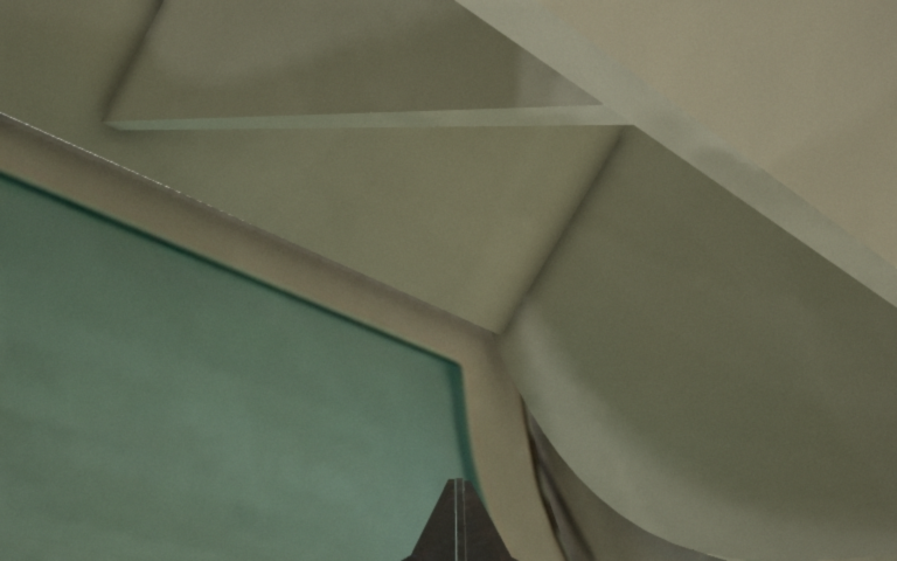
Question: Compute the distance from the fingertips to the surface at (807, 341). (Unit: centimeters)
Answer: 28.0 centimetres

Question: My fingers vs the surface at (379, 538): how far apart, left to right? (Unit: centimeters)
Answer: Left: 3.0 centimetres

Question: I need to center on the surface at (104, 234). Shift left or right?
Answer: Left

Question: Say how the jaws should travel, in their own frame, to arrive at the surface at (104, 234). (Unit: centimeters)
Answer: Left: 14.4 centimetres, down: 4.6 centimetres and forward: 24.5 centimetres

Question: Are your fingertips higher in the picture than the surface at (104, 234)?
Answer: No

